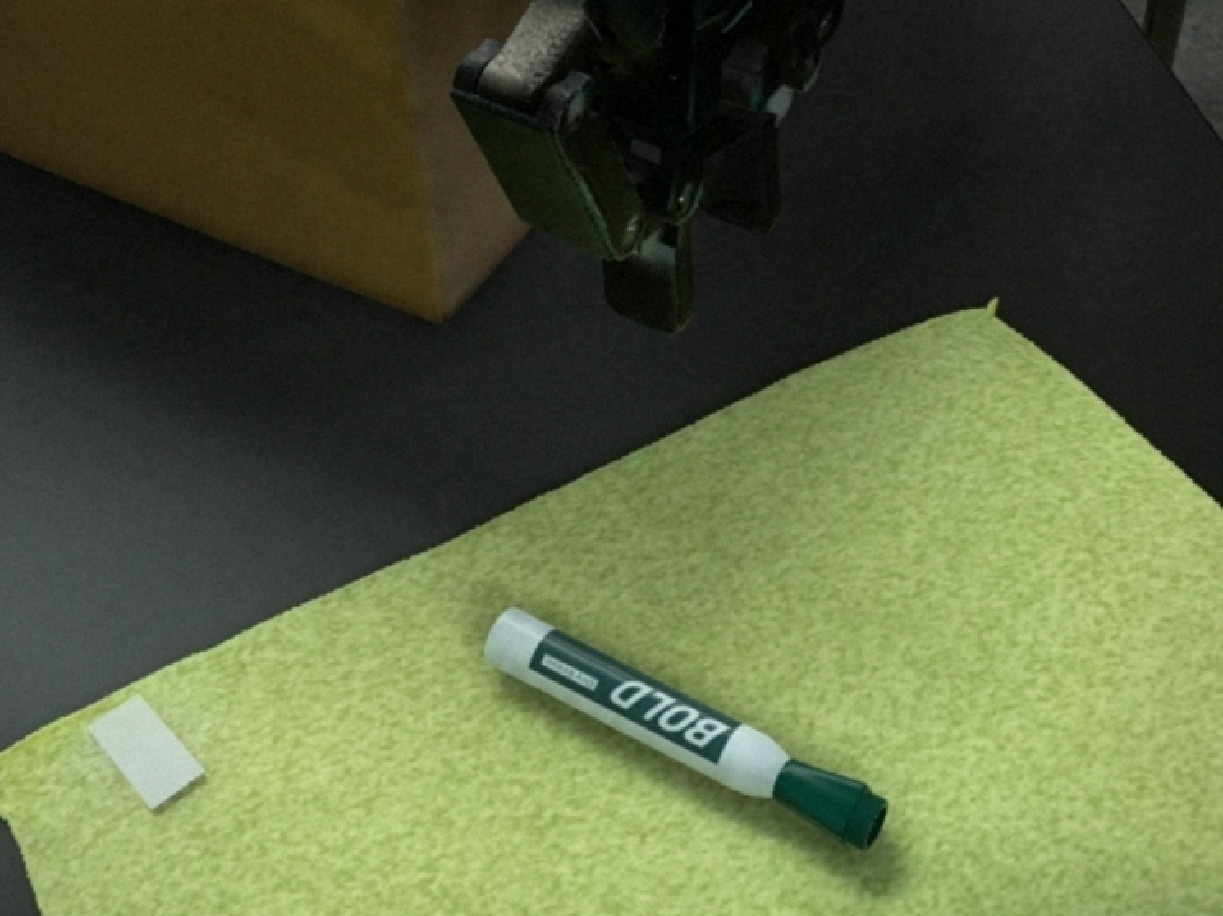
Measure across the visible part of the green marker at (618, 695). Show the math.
Real size ≈ 9.4 cm
Endpoints: (491, 630), (777, 776)
Size in the image = sqrt((777 - 491)^2 + (776 - 630)^2) = 321 px
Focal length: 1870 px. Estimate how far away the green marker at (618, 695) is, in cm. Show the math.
Depth = focal length * real size / size in the image = 1870 * 9.4 / 321 = 54.8 cm
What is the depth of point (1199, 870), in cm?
49.6
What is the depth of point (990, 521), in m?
0.583
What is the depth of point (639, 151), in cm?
72.7
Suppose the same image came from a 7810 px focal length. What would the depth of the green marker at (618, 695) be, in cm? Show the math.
Depth = focal length * real size / size in the image = 7810 * 9.4 / 321 = 228.7 cm
